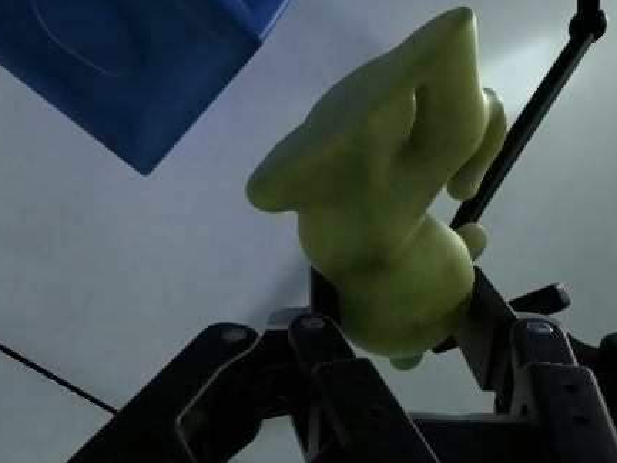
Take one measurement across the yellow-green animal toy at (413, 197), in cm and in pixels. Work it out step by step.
Real size ~ 6.1 cm
Opposite edges: (315, 267), (507, 131)
Apparent size = sqrt((507 - 315)**2 + (267 - 131)**2) = 235 px
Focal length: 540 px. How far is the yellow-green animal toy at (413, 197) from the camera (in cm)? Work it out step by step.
Depth = focal length * real size / apparent size = 540 * 6.1 / 235 = 14.0 cm
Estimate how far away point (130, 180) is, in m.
0.629
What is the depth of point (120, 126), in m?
0.126
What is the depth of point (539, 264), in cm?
90.5
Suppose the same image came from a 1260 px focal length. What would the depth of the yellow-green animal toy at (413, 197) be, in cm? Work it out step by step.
Depth = focal length * real size / apparent size = 1260 * 6.1 / 235 = 32.7 cm
